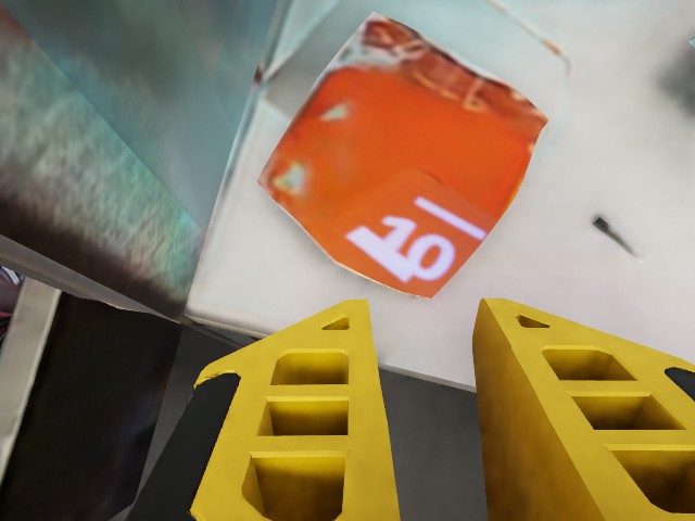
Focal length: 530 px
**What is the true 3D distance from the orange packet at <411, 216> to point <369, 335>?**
79 mm

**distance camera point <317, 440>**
62 mm

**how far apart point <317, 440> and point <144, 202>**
77 mm

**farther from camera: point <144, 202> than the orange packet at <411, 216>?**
no

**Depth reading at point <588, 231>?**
161 mm

